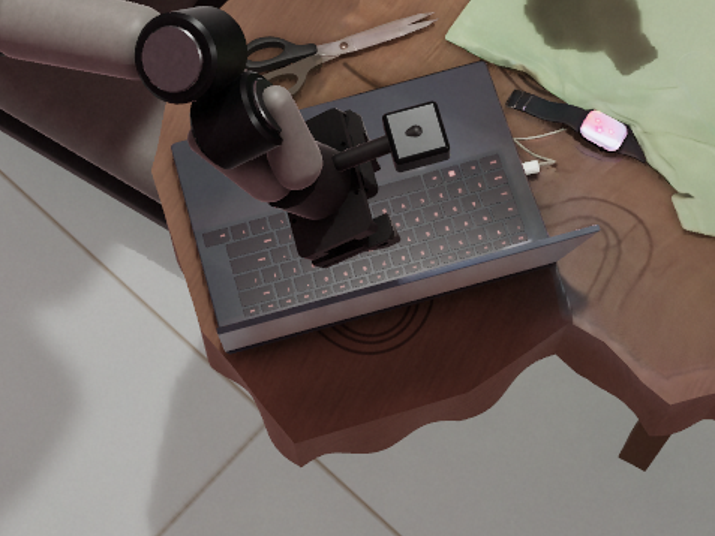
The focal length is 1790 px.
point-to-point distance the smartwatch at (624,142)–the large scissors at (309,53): 0.32m
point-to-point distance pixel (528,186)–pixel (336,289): 0.21m
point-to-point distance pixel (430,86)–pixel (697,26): 0.28m
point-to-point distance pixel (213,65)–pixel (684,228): 0.64m
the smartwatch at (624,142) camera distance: 1.76m
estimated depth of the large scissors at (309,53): 1.80m
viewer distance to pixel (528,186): 1.72m
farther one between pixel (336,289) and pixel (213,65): pixel (336,289)
